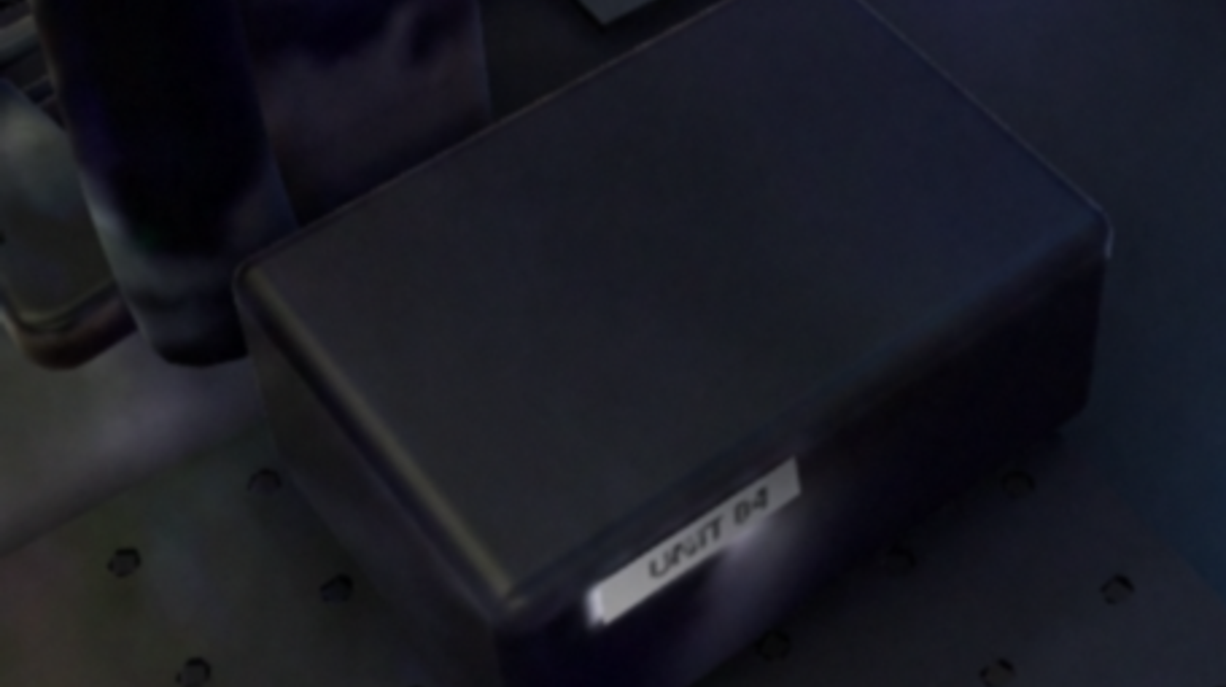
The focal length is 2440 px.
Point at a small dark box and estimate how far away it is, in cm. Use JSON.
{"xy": [513, 383], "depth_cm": 36.2}
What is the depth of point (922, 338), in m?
0.37
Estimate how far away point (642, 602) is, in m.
0.35
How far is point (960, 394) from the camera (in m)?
0.38
